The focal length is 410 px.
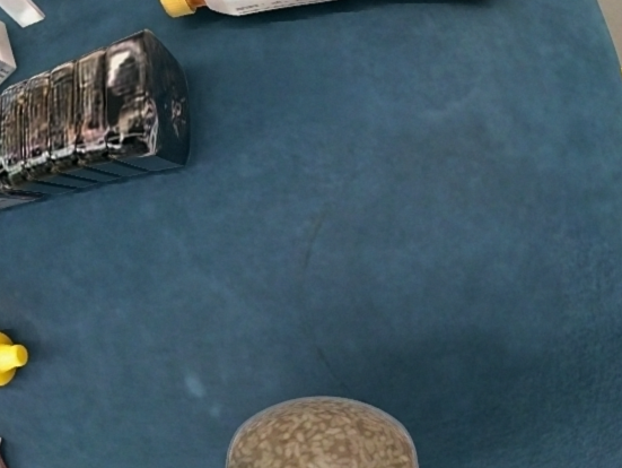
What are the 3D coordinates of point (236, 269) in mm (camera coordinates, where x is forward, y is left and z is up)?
(242, 45, -21)

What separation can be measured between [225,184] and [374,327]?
12.5 centimetres

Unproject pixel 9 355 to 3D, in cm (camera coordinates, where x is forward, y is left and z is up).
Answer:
(21.9, 21.1, -7.9)

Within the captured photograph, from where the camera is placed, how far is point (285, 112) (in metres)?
0.242

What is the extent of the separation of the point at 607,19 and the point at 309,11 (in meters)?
1.279

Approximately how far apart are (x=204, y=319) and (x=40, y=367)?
0.149 meters

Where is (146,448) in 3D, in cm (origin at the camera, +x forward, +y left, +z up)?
(24.4, 11.9, -15.0)

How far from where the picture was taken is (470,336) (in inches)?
9.22

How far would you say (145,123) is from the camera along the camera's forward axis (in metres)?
0.178

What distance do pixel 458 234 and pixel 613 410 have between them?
7.53 inches

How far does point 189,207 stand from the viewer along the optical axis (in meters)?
0.245

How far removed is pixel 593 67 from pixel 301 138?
222 millimetres

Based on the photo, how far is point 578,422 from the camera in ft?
0.748

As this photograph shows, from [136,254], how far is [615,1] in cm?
152.3

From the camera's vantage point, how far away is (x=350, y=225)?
239 millimetres

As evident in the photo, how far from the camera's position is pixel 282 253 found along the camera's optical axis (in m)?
0.241

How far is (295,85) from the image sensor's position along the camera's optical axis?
0.242m

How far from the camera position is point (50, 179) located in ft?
0.652
